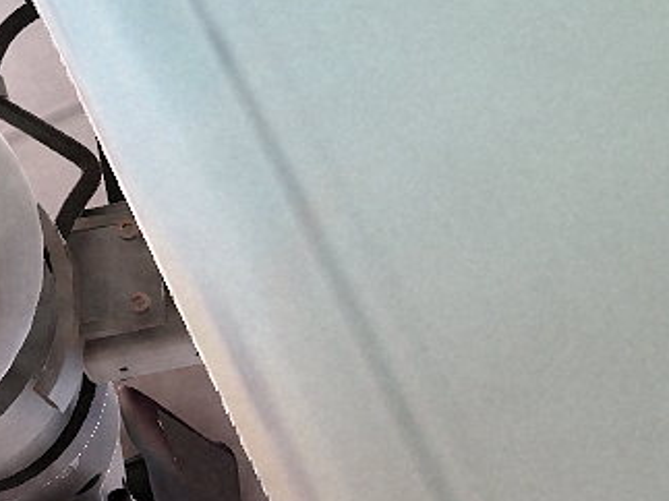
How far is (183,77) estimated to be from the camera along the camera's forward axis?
0.99 meters

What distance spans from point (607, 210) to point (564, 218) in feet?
0.03

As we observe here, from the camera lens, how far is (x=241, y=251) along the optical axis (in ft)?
3.22

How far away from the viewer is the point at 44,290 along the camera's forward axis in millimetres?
1089

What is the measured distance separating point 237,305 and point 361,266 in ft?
0.10

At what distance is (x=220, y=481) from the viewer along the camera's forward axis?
139.6 cm

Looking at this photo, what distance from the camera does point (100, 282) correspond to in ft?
3.60

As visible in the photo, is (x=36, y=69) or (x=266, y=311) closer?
(x=266, y=311)

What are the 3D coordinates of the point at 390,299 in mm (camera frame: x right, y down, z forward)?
(13, 11, 978)

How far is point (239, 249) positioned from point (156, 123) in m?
0.04

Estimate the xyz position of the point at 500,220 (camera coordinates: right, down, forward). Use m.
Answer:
(0.038, -0.007, 0.986)

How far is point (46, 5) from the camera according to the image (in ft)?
3.27

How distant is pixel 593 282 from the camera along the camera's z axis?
0.98 meters

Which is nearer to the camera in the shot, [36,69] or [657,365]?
[657,365]

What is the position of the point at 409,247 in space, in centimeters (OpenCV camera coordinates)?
(1.7, -0.1, 98.2)

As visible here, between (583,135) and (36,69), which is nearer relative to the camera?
(583,135)

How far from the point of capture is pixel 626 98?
3.270 ft

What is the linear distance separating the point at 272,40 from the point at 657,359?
11.5 centimetres

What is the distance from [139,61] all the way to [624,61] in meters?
0.11

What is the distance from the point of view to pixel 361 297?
3.209 ft
